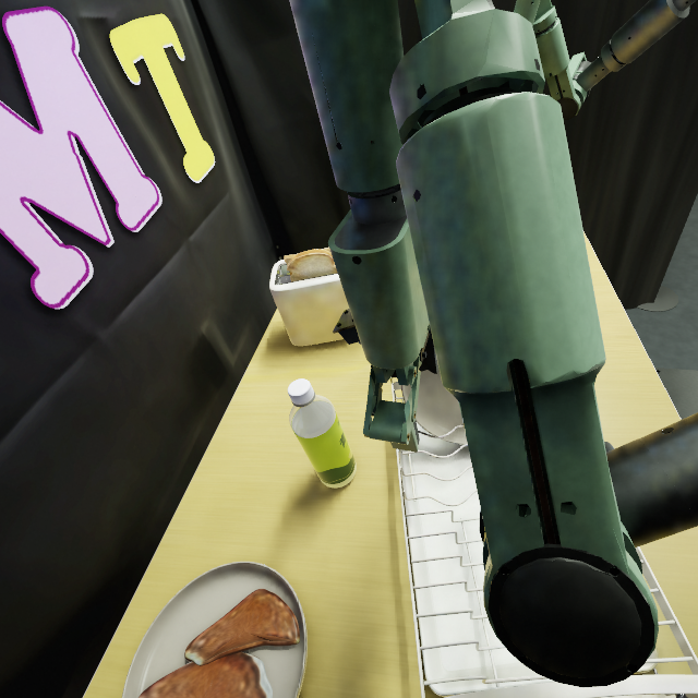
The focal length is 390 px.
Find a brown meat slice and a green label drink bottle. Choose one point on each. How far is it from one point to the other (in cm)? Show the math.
Brown meat slice: at (256, 617), depth ≈ 48.2 cm
Green label drink bottle: at (314, 423), depth ≈ 50.8 cm
Gap in the image plane ≈ 24.4 cm
Depth gap = 50.8 − 48.2 = 2.6 cm
Straight-line distance = √(gap in the image plane² + depth gap²) = √(24.4² + 2.6²) = 24.5 cm
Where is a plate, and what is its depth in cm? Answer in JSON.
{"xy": [175, 634], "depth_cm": 49.3}
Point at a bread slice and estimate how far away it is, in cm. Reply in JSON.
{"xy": [320, 265], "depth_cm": 76.2}
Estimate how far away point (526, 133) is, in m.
0.122
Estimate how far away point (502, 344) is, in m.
0.129
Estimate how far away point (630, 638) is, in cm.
14.8
